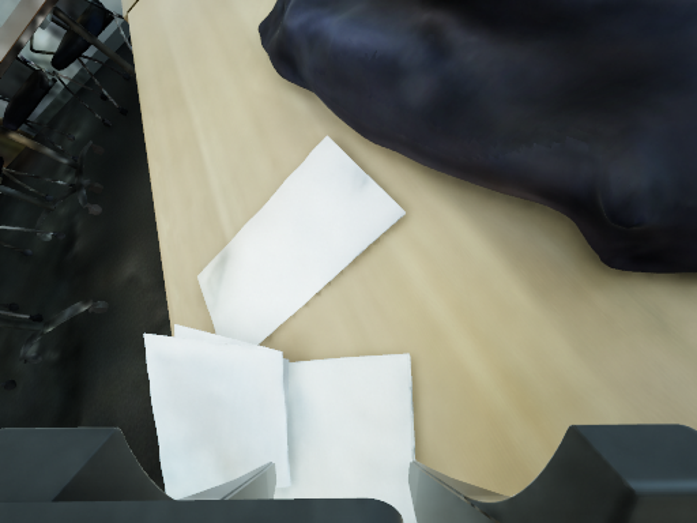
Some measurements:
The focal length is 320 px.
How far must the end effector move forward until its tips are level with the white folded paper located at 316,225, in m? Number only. 0.167
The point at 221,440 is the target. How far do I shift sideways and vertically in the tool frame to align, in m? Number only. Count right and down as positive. (-0.086, 0.062)
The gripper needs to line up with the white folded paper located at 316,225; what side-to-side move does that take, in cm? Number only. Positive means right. -2.1
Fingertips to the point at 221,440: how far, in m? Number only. 0.130
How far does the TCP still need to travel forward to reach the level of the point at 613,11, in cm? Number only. 8.4
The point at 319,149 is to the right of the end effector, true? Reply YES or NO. NO
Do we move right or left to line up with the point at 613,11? right
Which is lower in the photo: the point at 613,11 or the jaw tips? the jaw tips
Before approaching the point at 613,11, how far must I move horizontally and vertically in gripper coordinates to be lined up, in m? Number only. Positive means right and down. (0.136, -0.198)
